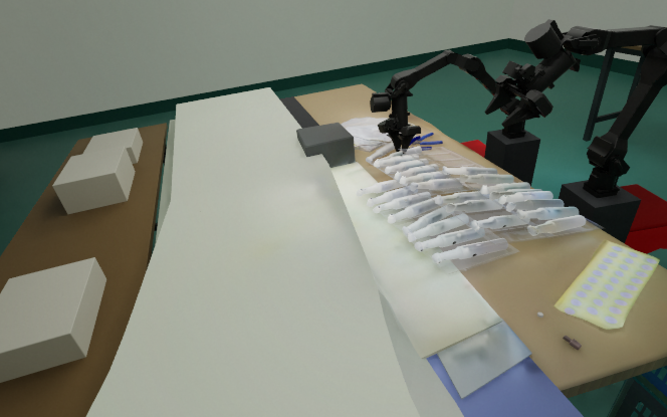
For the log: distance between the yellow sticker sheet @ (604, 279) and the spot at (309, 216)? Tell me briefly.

Around 699 mm, point to point.

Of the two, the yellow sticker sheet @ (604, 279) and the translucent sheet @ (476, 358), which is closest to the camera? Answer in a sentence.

The nearer one is the translucent sheet.

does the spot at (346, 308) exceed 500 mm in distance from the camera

Yes

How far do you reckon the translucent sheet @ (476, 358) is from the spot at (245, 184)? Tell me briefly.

~834 mm

